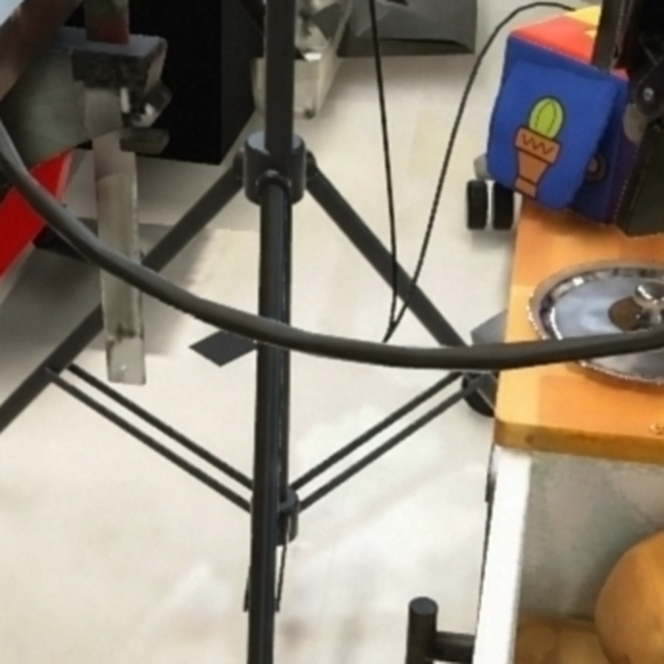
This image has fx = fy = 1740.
<question>Estimate how far from the lens the spot at (380, 137) is.
A: 4.3 metres B: 2.2 metres</question>
<answer>B</answer>
<question>Is the spot at (118, 70) nearer to the point the photo was taken from than the spot at (316, 189)?
A: Yes B: No</question>
<answer>A</answer>
<question>Distance of the spot at (316, 189) relative to the spot at (308, 426)?
A: 0.4 metres B: 1.2 metres C: 2.0 metres D: 0.7 metres</question>
<answer>A</answer>
<question>Is the spot at (131, 557) or the light stand located at (260, 170) the nearer one?
A: the light stand located at (260, 170) B: the spot at (131, 557)</question>
<answer>A</answer>
<question>quick q: the spot at (308, 426) under 0.8 metres from the cam?
A: No B: Yes</question>
<answer>A</answer>
